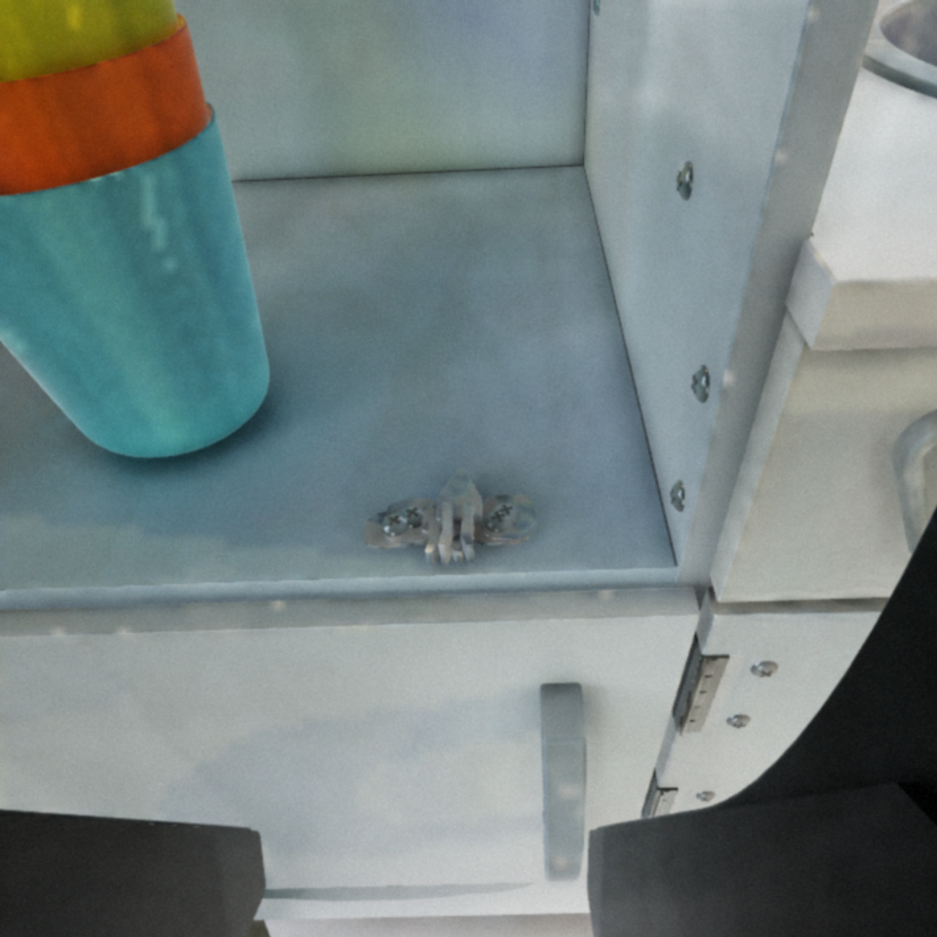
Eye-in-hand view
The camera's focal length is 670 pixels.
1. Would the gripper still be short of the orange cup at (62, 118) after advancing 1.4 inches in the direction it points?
yes
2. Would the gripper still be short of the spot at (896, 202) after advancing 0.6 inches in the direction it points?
yes
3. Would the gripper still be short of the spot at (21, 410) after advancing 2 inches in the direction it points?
yes
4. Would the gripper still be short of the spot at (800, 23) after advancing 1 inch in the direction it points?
no
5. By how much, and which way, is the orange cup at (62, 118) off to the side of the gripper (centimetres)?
I'd say 7.5 centimetres to the left.
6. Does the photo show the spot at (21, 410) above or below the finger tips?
In the photo, the spot at (21, 410) is above the finger tips.
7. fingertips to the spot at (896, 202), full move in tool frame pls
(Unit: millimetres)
It's 80 millimetres to the right, 103 millimetres up and 36 millimetres forward.
